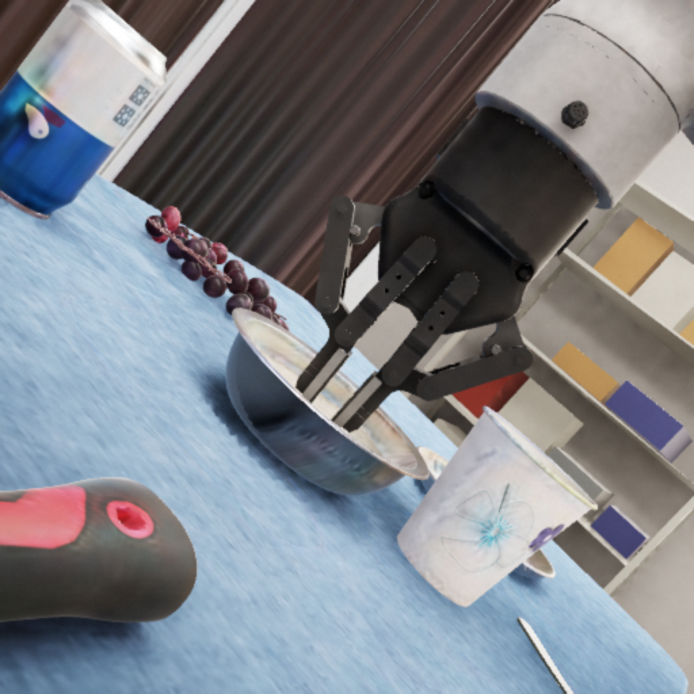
[request] how far is the metal spoon at pixel 561,685 from the dark red grapes at pixel 236,282 in real life
I need it in centimetres.
[reply] 35.0 centimeters
[request] What's the distance between point 458,372 and the metal bowl at pixel 294,430 in centimetres?
[reply] 8.7 centimeters
[request] Quick one: depth of the dark red grapes at pixel 236,282 in centimetres?
[reply] 60.1 centimeters
[request] Could you estimate how far the metal spoon at pixel 561,685 is from the camera in centimetres?
[reply] 40.8 centimeters
[request] At what distance from the camera does the white cup at pixel 488,499 appear in centimetres?
[reply] 40.0 centimeters
[request] Is the distance from the camera to point 388,424 greater than the distance to the metal bowl at pixel 294,430?
[reply] yes
[request] For point 132,598 and point 458,372, whose distance to the camera is larger?
[reply] point 458,372
[request] Quick one: depth of point 44,685 in centimetres?
[reply] 16.5 centimeters
